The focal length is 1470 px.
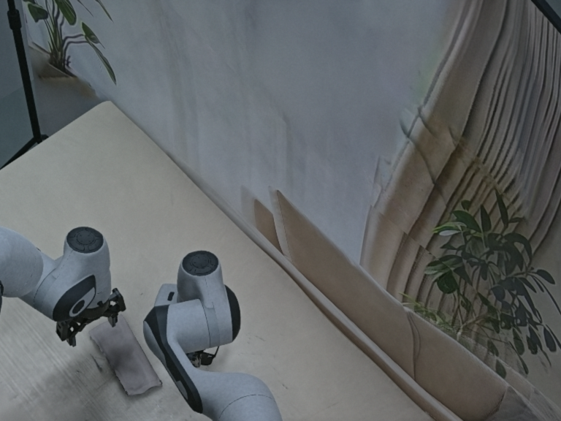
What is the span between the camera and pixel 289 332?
3127 millimetres

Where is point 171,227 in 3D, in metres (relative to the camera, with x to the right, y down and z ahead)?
(-0.244, 0.038, 3.271)

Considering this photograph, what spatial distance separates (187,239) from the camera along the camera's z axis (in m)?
3.254

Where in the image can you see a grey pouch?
[116,339]

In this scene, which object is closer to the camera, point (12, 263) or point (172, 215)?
point (12, 263)

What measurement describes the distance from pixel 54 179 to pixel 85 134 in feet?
0.484

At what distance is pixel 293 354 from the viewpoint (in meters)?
3.094

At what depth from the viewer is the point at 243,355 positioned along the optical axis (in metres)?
3.087

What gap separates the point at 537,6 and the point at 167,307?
998mm

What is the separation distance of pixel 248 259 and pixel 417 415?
20.29 inches

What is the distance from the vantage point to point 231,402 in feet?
8.361

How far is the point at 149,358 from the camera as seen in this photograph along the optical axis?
3.070 m

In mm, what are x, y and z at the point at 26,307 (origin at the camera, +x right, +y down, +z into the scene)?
(-541, 206, 3127)

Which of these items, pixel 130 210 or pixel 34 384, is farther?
pixel 130 210

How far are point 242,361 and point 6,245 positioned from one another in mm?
806

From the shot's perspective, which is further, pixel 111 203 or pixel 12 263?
pixel 111 203

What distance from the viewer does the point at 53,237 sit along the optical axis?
323.6cm

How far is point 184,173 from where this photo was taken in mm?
3362
